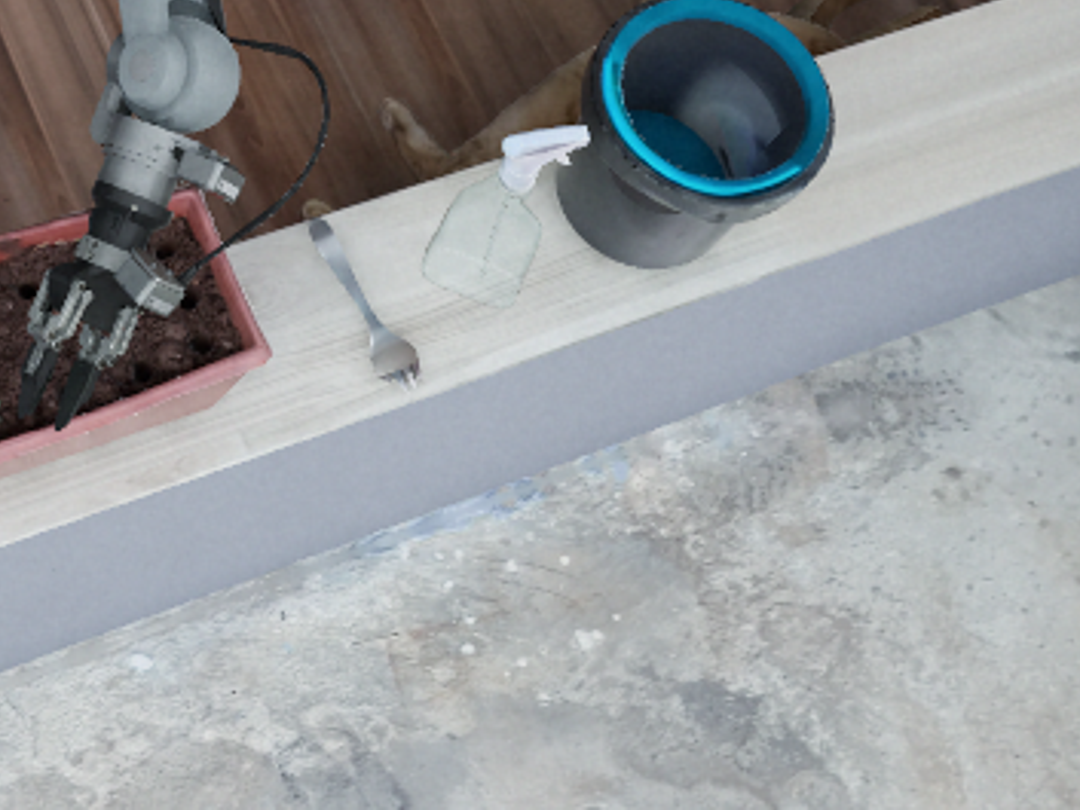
What's the minimum gripper opening that fits around the dark round container @ 662,114? A rough figure will do.
The dark round container @ 662,114 measures 0.3 meters across.
Guess how far the terracotta planter @ 191,389 is from the lens. A rough figure will do.
From where the picture was taken, the terracotta planter @ 191,389 is about 2.3 meters away.
Find the depth of the clear spray bottle @ 491,227. A rough figure will do.
The image puts the clear spray bottle @ 491,227 at a depth of 2.5 meters.
